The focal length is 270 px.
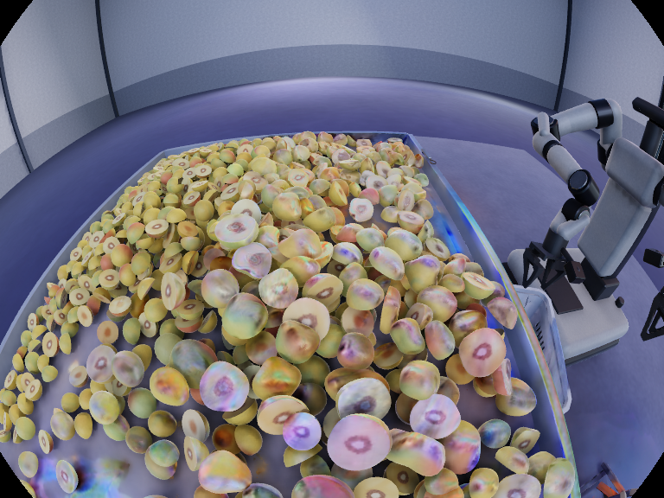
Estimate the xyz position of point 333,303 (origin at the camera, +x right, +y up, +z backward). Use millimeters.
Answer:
(2, -84, -405)

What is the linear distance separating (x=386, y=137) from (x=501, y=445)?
107.5 cm

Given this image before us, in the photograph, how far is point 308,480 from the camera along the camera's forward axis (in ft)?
0.652

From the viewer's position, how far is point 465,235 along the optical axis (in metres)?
0.572

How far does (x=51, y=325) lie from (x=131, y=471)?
1.333 feet

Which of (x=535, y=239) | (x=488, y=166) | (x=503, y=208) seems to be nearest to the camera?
(x=535, y=239)

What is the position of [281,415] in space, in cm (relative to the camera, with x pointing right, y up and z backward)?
(-5.7, -18.7, -25.8)

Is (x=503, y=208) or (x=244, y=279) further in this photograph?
(x=503, y=208)

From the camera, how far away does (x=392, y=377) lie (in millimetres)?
329

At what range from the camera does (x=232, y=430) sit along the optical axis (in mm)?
262

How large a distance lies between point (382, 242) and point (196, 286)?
33.2 cm

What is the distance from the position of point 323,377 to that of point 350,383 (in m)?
0.084

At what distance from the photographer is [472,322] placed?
34.6 cm

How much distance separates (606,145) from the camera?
466 millimetres

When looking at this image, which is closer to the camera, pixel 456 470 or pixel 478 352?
pixel 456 470

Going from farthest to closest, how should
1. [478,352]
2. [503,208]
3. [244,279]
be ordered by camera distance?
[503,208]
[244,279]
[478,352]

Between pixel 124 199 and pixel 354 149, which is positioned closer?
pixel 124 199

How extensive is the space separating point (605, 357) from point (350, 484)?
119.2 cm

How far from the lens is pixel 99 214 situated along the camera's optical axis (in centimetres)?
67.7

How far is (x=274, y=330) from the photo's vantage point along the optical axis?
0.383 m

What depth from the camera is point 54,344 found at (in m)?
0.325

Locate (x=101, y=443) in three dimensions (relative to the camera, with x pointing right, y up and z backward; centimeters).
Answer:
(-37.0, -31.3, -23.1)

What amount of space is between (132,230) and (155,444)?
43.9 centimetres
